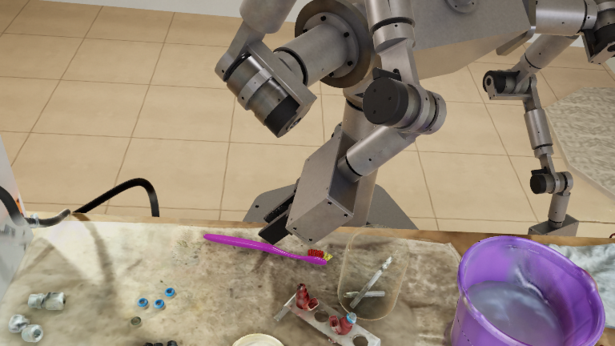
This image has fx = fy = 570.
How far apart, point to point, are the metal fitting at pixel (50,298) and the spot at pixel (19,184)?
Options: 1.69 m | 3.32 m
1.69 m
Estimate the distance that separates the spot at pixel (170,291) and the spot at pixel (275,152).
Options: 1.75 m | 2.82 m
1.75 m
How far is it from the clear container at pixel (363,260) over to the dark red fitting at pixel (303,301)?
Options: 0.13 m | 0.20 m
0.13 m
